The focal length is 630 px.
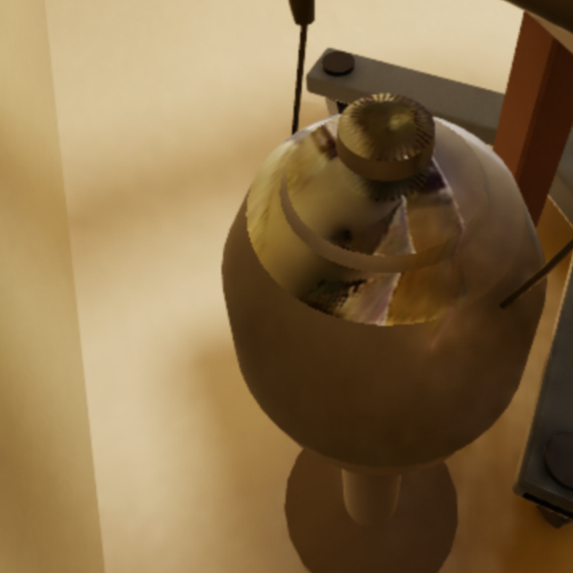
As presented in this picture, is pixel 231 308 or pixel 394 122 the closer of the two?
pixel 394 122

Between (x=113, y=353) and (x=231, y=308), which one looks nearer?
(x=231, y=308)

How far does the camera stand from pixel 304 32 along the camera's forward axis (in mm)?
287

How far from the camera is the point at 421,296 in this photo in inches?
10.71

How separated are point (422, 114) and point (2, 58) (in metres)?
0.869

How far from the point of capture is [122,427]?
88.1 cm

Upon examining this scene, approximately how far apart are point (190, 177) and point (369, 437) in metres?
0.852

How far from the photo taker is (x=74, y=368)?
886mm

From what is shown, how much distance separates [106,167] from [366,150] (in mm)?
965

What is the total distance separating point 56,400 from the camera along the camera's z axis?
77.7cm

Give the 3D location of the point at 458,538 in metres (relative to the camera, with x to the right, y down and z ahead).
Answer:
(0.199, 0.286, 0.771)

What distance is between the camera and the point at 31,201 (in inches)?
34.91

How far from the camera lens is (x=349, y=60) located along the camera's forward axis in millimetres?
1016

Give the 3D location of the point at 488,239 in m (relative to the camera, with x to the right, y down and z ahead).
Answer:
(0.091, -0.021, 0.280)

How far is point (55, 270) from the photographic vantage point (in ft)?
3.012

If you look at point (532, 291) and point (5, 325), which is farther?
point (5, 325)

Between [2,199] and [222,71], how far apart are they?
63.1cm
